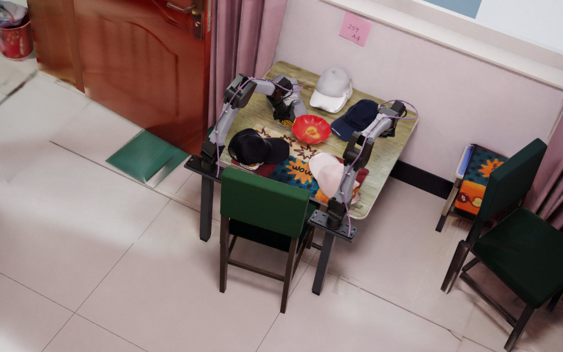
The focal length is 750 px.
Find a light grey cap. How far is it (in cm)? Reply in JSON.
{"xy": [335, 79], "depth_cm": 372.4}
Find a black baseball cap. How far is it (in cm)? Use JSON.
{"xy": [261, 150], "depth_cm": 340.0}
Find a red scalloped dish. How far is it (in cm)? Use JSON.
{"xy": [314, 126], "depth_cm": 360.7}
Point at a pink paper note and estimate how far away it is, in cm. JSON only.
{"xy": [350, 29], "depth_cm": 365.3}
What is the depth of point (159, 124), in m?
4.094
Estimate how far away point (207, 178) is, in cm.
338.3
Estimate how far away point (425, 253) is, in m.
3.821
